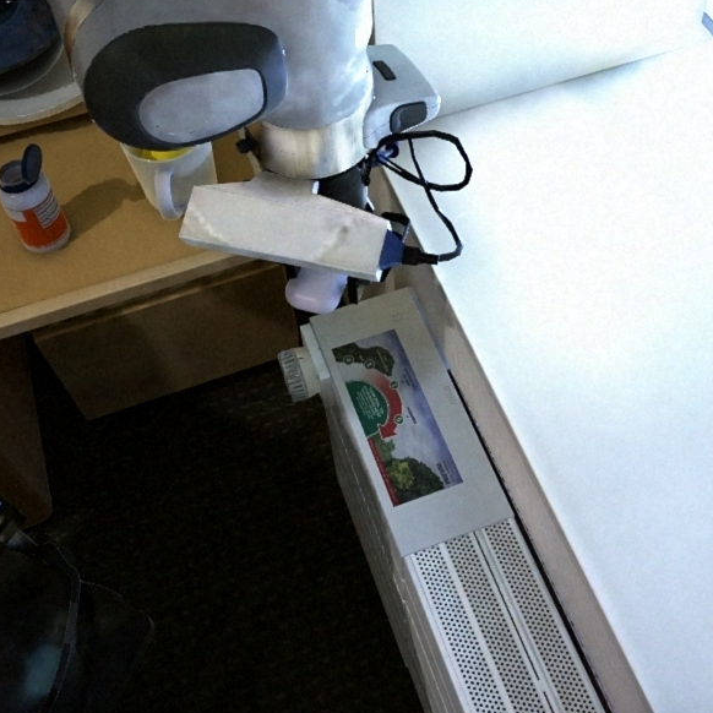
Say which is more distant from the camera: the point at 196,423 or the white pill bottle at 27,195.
point at 196,423
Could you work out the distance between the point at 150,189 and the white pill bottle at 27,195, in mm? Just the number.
122
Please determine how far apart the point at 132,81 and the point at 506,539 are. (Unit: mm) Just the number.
588
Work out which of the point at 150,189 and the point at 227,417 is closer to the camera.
point at 150,189
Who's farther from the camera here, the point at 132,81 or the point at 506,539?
point at 506,539
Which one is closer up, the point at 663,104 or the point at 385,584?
point at 663,104
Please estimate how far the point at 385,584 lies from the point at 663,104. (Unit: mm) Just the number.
663
